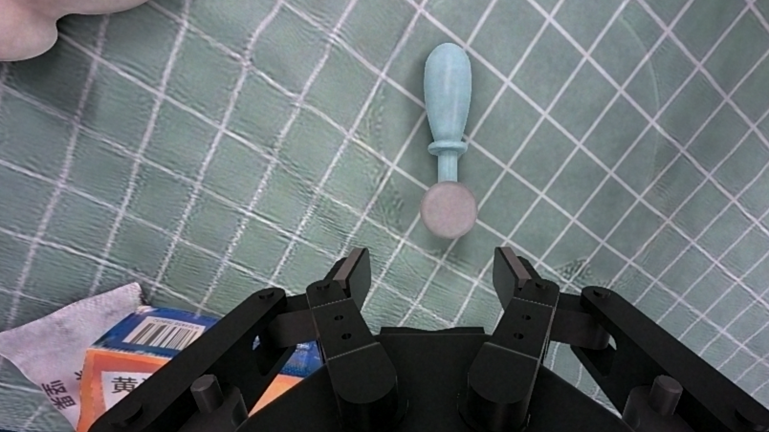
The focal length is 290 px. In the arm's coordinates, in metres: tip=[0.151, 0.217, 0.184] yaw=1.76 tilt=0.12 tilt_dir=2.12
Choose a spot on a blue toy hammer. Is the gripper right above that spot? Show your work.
Blue toy hammer: at (449, 93)
Spot straight below the gripper: (418, 219)
Error right in the image ≈ 0.019 m
Error up in the image ≈ 0.089 m
Image right, in the arm's axes = (cos(yaw), sin(yaw)) = (cos(1.76), sin(1.76)) = (-0.188, 0.982)
Image up, in the arm's axes = (-sin(yaw), cos(yaw)) = (-0.982, -0.188)
Move = error right · image right + error up · image up = 0.019 · (-0.188, 0.982) + 0.089 · (-0.982, -0.188) = (-0.091, 0.002) m
New position = tip + move = (0.151, 0.217) + (-0.091, 0.002) = (0.060, 0.219) m
Length of the move = √((-0.091)² + 0.002²) = 0.091 m
Lined up (within 0.02 m)? 0.091 ≥ 0.02, so no
